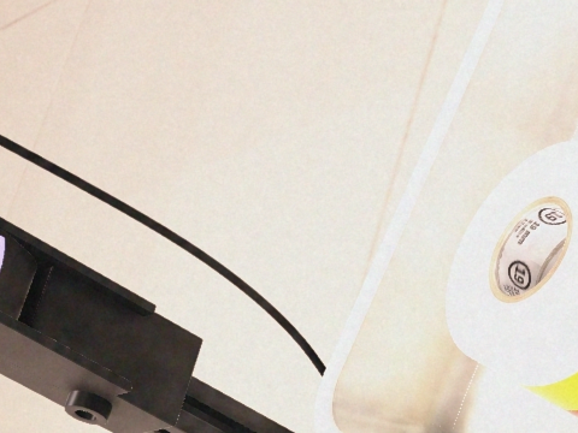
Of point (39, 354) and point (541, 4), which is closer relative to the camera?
point (39, 354)

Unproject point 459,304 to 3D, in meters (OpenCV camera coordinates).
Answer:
(0.054, 0.028, 0.671)

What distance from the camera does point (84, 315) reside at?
26.74 inches

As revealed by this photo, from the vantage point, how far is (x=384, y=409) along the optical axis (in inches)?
29.22

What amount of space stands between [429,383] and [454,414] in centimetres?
1.4

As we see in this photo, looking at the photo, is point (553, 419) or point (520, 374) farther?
point (553, 419)

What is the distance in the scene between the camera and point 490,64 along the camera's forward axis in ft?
2.530

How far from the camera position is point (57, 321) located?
67.3cm

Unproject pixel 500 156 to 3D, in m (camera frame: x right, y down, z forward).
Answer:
(0.077, -0.022, 0.768)

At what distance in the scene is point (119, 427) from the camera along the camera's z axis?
70.8 cm

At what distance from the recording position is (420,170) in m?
0.760

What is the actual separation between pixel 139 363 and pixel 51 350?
0.123ft

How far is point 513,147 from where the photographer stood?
2.525 ft

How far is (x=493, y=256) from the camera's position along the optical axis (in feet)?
2.194

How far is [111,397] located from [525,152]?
18.7 centimetres

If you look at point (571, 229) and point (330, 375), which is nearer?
point (571, 229)

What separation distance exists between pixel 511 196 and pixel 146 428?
143 mm
